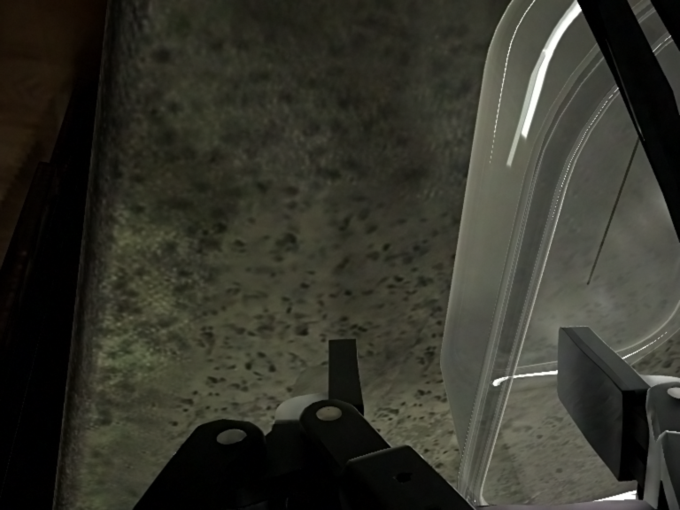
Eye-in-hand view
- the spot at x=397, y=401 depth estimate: 0.259m.
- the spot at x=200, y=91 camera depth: 0.156m.
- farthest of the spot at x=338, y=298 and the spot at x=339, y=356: The spot at x=338, y=298.
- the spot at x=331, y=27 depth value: 0.152m.
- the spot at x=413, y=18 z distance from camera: 0.154m.
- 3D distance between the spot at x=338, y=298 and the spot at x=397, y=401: 0.070m.
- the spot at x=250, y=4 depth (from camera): 0.145m.
